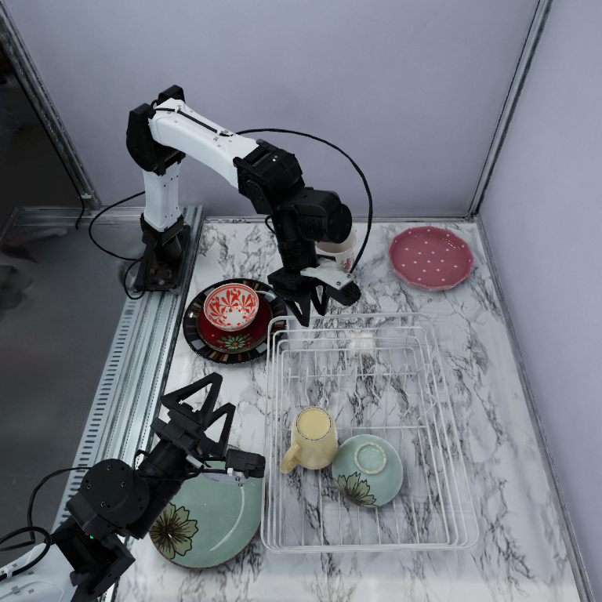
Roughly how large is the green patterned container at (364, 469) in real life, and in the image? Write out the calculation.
Real span ≈ 11.4 cm
Edges: (342, 496), (392, 446)
Span in pixels = √((392 − 342)² + (496 − 446)²) = 71 px
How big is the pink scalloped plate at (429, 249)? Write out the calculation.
Real span ≈ 19.4 cm
Edges: (389, 247), (471, 269)
Span in pixels = √((471 − 389)² + (269 − 247)²) = 85 px
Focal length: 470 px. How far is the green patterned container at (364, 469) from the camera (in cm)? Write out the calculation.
Depth = focal length × real span ÷ span in pixels = 470 × 11.4 ÷ 71 = 75.5 cm
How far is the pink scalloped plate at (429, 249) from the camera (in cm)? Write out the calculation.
Depth = focal length × real span ÷ span in pixels = 470 × 19.4 ÷ 85 = 107.3 cm
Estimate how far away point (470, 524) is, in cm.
76.8
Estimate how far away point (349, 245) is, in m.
1.024
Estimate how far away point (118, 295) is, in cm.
109.5
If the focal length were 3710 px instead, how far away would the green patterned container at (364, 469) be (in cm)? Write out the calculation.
Depth = focal length × real span ÷ span in pixels = 3710 × 11.4 ÷ 71 = 595.7 cm
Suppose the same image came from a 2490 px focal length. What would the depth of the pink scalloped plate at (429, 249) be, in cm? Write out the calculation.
Depth = focal length × real span ÷ span in pixels = 2490 × 19.4 ÷ 85 = 568.3 cm
